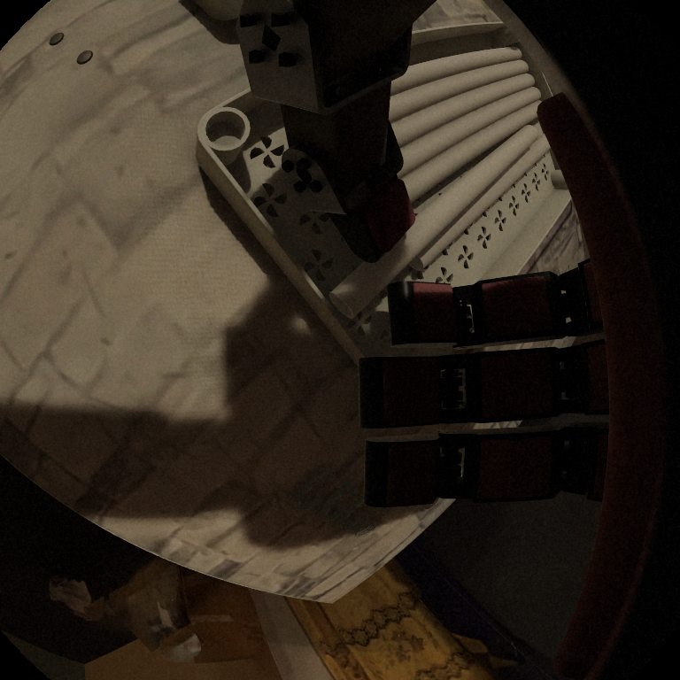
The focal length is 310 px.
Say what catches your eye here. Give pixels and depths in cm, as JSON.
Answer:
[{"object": "white tube", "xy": [373, 283], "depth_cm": 11.5}]

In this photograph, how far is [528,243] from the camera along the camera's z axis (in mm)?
183

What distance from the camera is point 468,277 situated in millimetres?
183

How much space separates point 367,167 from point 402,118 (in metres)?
0.064

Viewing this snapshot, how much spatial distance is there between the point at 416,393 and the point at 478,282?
60 millimetres

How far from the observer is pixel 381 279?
11.6cm

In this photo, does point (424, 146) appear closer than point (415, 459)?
No

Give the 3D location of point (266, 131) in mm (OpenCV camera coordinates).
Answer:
(-31, -88, 107)

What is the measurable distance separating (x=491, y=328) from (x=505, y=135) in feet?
0.462

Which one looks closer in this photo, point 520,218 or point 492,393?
point 492,393

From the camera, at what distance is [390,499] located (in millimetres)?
101

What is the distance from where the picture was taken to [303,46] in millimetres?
40

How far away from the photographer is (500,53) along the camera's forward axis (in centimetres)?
13.0

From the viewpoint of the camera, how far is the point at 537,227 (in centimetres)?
19.0

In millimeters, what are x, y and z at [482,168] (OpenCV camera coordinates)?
(77, -92, 136)

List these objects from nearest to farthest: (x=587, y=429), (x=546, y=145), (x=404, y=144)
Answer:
(x=587, y=429), (x=404, y=144), (x=546, y=145)

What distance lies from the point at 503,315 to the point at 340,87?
0.105m

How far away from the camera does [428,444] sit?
0.348 feet
